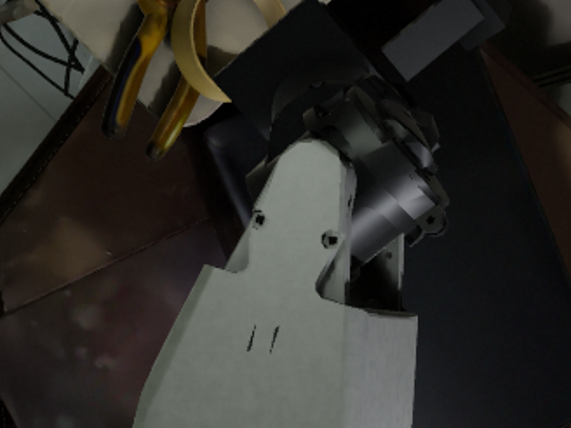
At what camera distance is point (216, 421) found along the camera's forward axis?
16.81 inches

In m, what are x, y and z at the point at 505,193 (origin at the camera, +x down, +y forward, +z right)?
(-0.016, 0.894, 0.174)

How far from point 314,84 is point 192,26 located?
0.835 feet

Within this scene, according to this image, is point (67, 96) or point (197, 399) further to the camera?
point (67, 96)

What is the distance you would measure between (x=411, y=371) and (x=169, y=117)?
13.86 inches

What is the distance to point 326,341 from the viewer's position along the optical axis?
415 millimetres

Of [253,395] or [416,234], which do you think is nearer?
[253,395]

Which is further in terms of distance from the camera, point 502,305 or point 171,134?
point 502,305

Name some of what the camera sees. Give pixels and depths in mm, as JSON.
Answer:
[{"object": "beige tape roll", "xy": [180, 49], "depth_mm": 764}, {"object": "yellow pliers", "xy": [126, 82], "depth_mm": 773}]

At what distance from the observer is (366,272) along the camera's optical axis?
49.8 cm

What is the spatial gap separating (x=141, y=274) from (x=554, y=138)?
0.378 metres

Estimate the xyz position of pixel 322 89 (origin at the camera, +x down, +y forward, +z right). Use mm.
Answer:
(-55, 508, 17)

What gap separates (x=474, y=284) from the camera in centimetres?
89.6

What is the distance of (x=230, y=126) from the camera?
0.860 meters

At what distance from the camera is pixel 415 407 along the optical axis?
0.896 meters

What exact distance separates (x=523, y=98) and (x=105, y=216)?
1.218 feet

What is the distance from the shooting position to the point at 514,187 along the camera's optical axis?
2.936 ft

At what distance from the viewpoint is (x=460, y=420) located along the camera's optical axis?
0.902 meters
